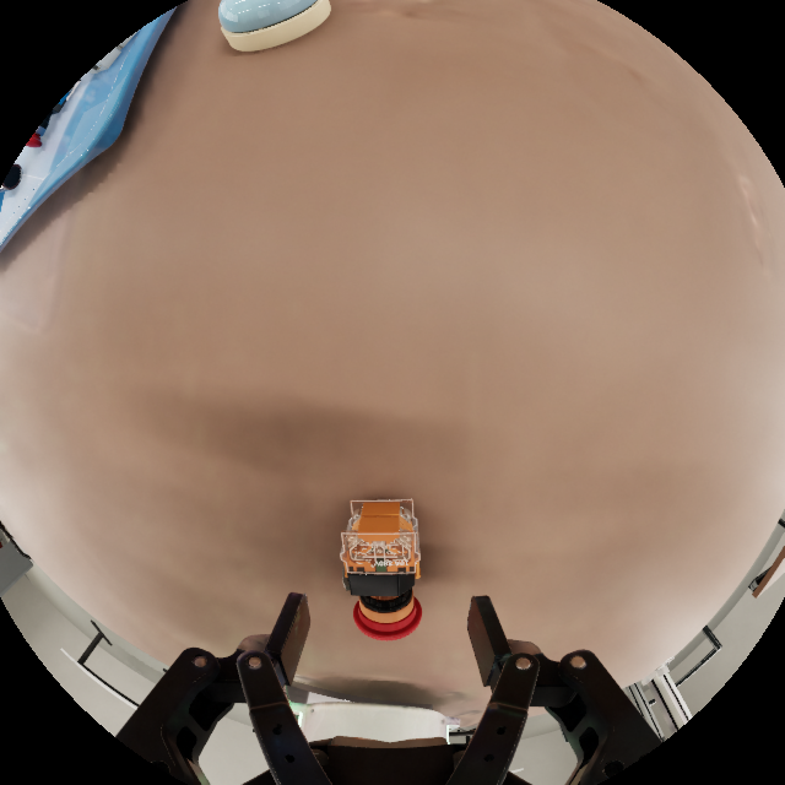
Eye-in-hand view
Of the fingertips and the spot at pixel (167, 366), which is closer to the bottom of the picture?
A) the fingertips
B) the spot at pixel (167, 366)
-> A
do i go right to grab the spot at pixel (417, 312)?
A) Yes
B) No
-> A
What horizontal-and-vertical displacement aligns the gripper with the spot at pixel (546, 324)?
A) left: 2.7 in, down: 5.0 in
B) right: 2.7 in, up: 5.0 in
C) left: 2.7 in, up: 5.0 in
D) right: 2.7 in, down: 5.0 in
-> B
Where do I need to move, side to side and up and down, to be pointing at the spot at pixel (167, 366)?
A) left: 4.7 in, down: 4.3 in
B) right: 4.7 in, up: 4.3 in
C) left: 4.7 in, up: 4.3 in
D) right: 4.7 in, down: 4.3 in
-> C
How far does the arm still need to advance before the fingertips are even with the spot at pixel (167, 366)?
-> 0.8 in.
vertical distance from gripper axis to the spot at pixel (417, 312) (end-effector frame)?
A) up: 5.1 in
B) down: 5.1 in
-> A
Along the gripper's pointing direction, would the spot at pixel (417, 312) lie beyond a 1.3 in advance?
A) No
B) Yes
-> A
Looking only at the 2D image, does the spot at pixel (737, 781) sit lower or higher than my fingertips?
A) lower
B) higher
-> A
